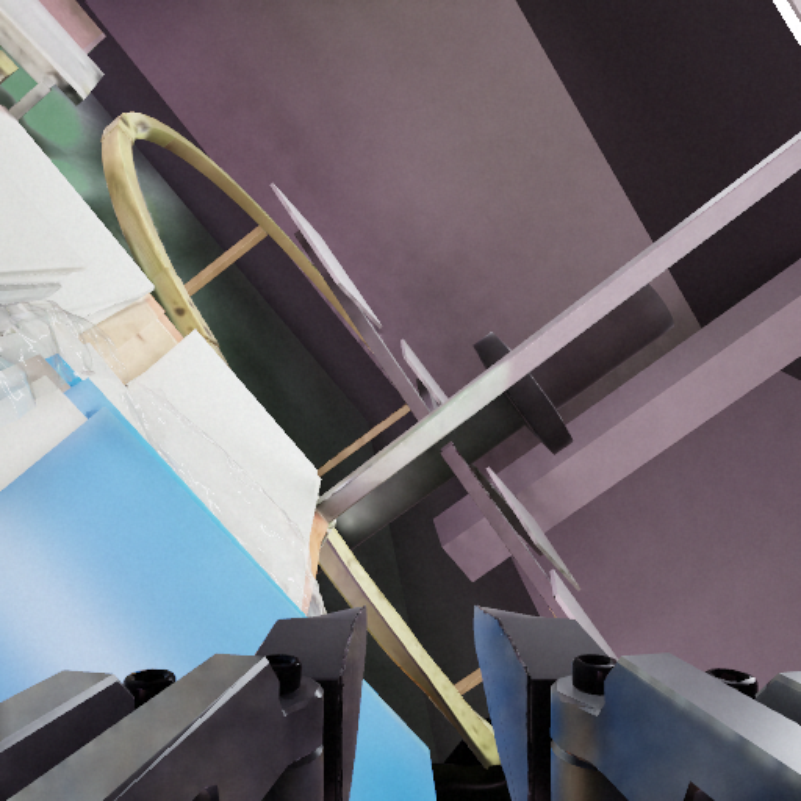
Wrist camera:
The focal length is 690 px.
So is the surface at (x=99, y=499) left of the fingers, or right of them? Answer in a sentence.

With the gripper as reference, the surface at (x=99, y=499) sits to the left.

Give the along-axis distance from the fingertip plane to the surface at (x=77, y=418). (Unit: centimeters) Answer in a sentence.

The approach-axis offset between the TCP and the surface at (x=77, y=418) is 25.9 centimeters.

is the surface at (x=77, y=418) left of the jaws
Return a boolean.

True

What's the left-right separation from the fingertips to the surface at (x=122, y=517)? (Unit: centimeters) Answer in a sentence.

Relative to the jaws, the side-to-side position of the surface at (x=122, y=517) is 15.6 centimeters left.

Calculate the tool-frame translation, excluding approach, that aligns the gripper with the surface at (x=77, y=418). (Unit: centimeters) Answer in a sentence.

The in-plane displacement from the gripper axis to the surface at (x=77, y=418) amounts to 19.4 centimeters left and 4.5 centimeters up.

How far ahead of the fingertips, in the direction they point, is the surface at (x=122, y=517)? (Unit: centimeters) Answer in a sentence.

The approach-axis offset between the TCP and the surface at (x=122, y=517) is 23.5 centimeters.

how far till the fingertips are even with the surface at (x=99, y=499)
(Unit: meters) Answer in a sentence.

The forward offset of the surface at (x=99, y=499) from the gripper's fingertips along the gripper's pointing direction is 0.226 meters.

